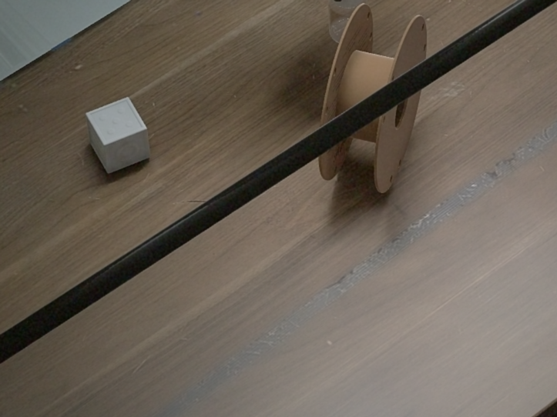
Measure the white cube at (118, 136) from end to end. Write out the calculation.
Actual size ≈ 7.2 cm
Opposite edges: (106, 105), (130, 165)
Size in the image = √((130 − 106)² + (165 − 105)²) = 65 px
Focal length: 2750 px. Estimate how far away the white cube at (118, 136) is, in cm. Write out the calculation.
Distance = focal length × actual size / size in the image = 2750 × 7.2 / 65 = 304.6 cm
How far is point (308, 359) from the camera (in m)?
2.934
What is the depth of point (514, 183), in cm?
307.5
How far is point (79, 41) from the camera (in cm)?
320.6
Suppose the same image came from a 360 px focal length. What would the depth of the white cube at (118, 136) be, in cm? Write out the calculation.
Distance = focal length × actual size / size in the image = 360 × 7.2 / 65 = 39.9 cm
